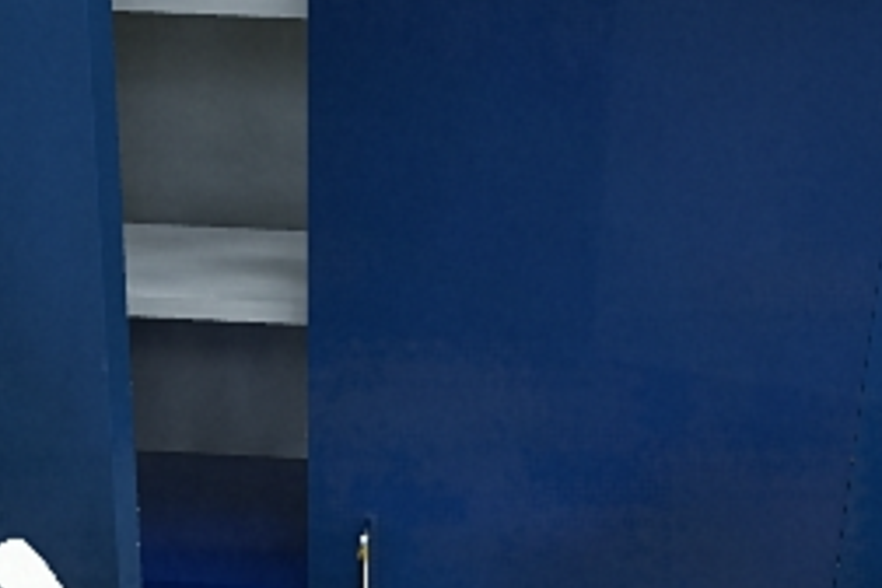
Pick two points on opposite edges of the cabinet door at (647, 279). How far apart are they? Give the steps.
True span ≈ 45.5 cm
Opposite edges: (308, 279), (878, 279)
Span in the image = 878 - 308 = 570 px
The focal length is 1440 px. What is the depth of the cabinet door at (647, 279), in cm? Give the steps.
Depth = focal length × true span / span in the image = 1440 × 45.5 / 570 = 114.9 cm
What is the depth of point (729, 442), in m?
1.20
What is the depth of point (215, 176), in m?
1.49
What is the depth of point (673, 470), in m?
1.21
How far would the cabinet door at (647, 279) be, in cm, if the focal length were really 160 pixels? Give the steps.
Depth = focal length × true span / span in the image = 160 × 45.5 / 570 = 12.8 cm
